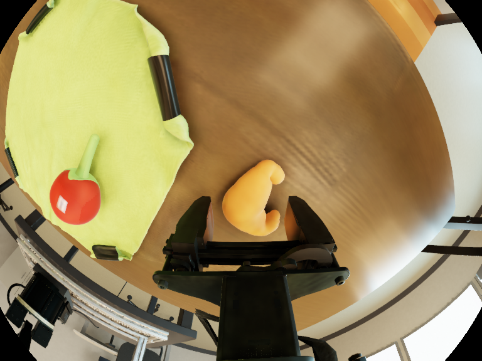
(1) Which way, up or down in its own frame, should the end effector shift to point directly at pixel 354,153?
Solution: up
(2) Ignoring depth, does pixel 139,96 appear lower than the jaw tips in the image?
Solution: no
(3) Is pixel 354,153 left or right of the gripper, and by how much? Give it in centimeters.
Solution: right: 8.7
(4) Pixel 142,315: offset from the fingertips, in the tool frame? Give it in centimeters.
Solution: left: 20.1, down: 27.8, forward: 1.1
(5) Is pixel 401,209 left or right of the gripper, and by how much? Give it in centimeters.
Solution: right: 18.0
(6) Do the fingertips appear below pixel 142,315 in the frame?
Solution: no
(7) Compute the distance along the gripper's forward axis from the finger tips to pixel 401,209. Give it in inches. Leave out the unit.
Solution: 0.6
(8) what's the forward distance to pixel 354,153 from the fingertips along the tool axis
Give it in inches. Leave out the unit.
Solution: 0.6
